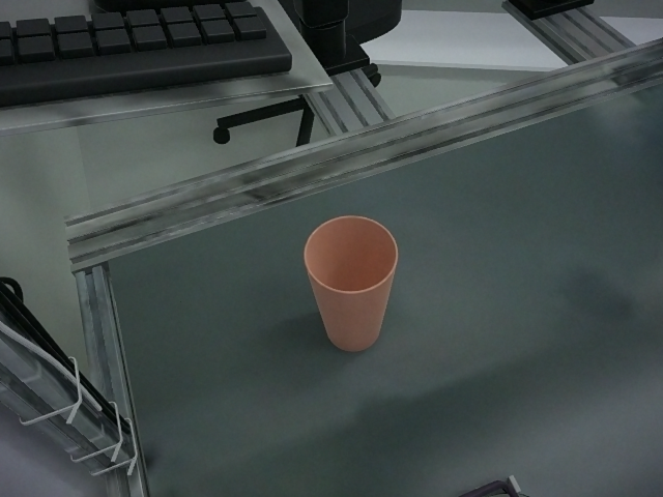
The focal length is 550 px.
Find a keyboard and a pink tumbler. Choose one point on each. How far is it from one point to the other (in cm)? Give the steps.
Keyboard: pixel (73, 45), depth ≈ 28.8 cm
Pink tumbler: pixel (359, 276), depth ≈ 53.6 cm
Difference across the image ≈ 21.0 cm
Depth difference = 53.6 − 28.8 = 24.8 cm
Straight-line distance = √(difference across the image² + depth difference²) = √(21.0² + 24.8²) = 32.5 cm
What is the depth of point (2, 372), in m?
0.340
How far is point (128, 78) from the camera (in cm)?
28.9
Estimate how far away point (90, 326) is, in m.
0.575
